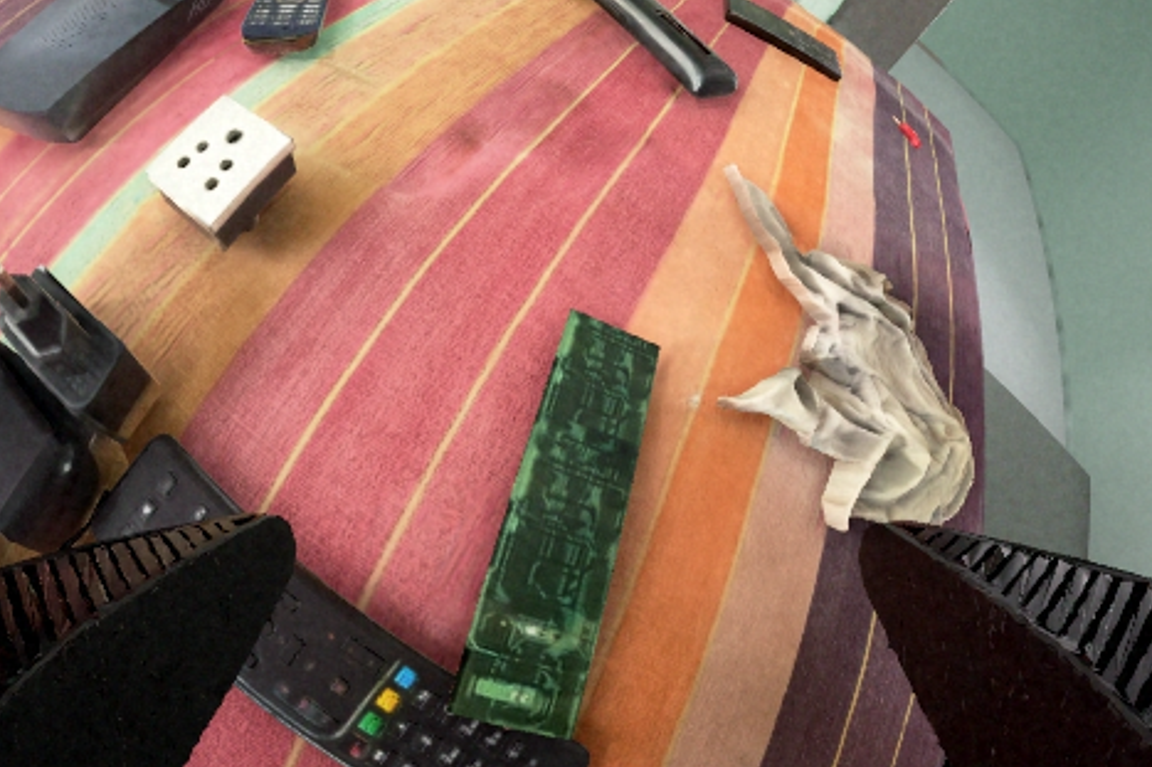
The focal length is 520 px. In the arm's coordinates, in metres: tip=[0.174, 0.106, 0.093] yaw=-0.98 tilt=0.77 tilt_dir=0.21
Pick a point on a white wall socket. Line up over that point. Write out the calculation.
White wall socket: pixel (196, 164)
Where the gripper would land: (503, 532)
Gap right in the image ≈ -0.135 m
Gap up in the image ≈ 0.109 m
Image right, in the arm's axes = (cos(yaw), sin(yaw)) = (cos(-0.98), sin(-0.98)) = (0.557, -0.830)
Image up, in the arm's axes = (-sin(yaw), cos(yaw)) = (0.830, 0.557)
Move = gap right × image right + gap up × image up = -0.135 × (0.557, -0.830) + 0.109 × (0.830, 0.557) = (0.015, 0.173) m
Goal = tip + move = (0.174, 0.106) + (0.015, 0.173) = (0.189, 0.279) m
Distance to move = √(0.015² + 0.173²) = 0.174 m
Lined up to begin with (within 0.02 m)? 0.174 ≥ 0.02, so no
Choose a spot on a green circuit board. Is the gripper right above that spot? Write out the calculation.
Green circuit board: pixel (504, 664)
Where the gripper would land: (503, 532)
Gap right in the image ≈ 0.000 m
Gap up in the image ≈ -0.042 m
Image right, in the arm's axes = (cos(yaw), sin(yaw)) = (cos(-0.98), sin(-0.98)) = (0.557, -0.830)
Image up, in the arm's axes = (-sin(yaw), cos(yaw)) = (0.830, 0.557)
Move = gap right × image right + gap up × image up = 0.000 × (0.557, -0.830) + (-0.042) × (0.830, 0.557) = (-0.035, -0.023) m
Goal = tip + move = (0.174, 0.106) + (-0.035, -0.023) = (0.139, 0.083) m
Distance to move = √((-0.035)² + (-0.023)²) = 0.042 m
Lined up (within 0.02 m)? 0.042 ≥ 0.02, so no
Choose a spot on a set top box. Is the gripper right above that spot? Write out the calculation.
Set top box: pixel (104, 57)
Where the gripper would land: (503, 532)
Gap right in the image ≈ -0.231 m
Gap up in the image ≈ 0.171 m
Image right, in the arm's axes = (cos(yaw), sin(yaw)) = (cos(-0.98), sin(-0.98)) = (0.557, -0.830)
Image up, in the arm's axes = (-sin(yaw), cos(yaw)) = (0.830, 0.557)
Move = gap right × image right + gap up × image up = -0.231 × (0.557, -0.830) + 0.171 × (0.830, 0.557) = (0.013, 0.287) m
Goal = tip + move = (0.174, 0.106) + (0.013, 0.287) = (0.187, 0.393) m
Distance to move = √(0.013² + 0.287²) = 0.287 m
Lined up (within 0.02 m)? 0.287 ≥ 0.02, so no
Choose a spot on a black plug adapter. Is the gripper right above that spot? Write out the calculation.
Black plug adapter: pixel (97, 393)
Where the gripper would land: (503, 532)
Gap right in the image ≈ -0.135 m
Gap up in the image ≈ 0.017 m
Image right, in the arm's axes = (cos(yaw), sin(yaw)) = (cos(-0.98), sin(-0.98)) = (0.557, -0.830)
Image up, in the arm's axes = (-sin(yaw), cos(yaw)) = (0.830, 0.557)
Move = gap right × image right + gap up × image up = -0.135 × (0.557, -0.830) + 0.017 × (0.830, 0.557) = (-0.061, 0.122) m
Goal = tip + move = (0.174, 0.106) + (-0.061, 0.122) = (0.113, 0.228) m
Distance to move = √((-0.061)² + 0.122²) = 0.136 m
Lined up (within 0.02 m)? 0.136 ≥ 0.02, so no
